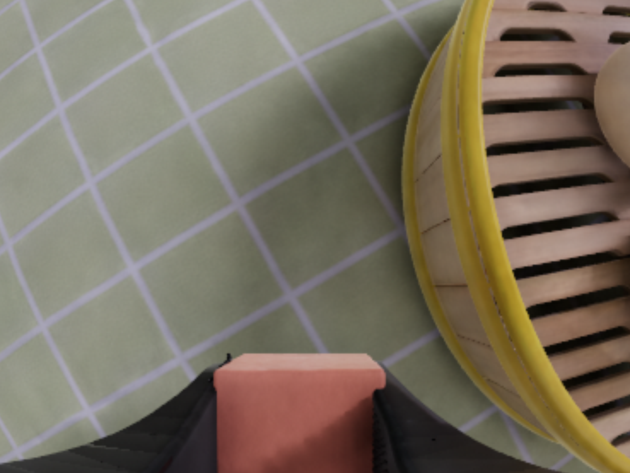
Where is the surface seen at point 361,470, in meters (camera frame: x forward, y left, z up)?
(0.083, -0.009, -0.046)

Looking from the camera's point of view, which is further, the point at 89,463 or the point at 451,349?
the point at 451,349

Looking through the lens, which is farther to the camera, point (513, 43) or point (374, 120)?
point (374, 120)

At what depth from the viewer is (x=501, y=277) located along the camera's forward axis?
98mm

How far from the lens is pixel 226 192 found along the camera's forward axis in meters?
0.168

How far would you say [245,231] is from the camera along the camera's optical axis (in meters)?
0.167

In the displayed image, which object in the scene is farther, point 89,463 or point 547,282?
point 547,282

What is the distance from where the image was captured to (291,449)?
0.274 feet

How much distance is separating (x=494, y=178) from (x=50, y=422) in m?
0.194

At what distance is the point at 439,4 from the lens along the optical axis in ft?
0.580

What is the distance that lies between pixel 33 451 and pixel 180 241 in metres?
0.115

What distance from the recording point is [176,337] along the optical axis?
0.533 feet

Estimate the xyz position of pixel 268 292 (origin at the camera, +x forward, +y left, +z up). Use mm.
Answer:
(164, 17, -20)

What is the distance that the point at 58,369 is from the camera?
0.528 feet

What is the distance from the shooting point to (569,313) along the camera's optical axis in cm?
13.7

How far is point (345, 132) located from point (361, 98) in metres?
0.015
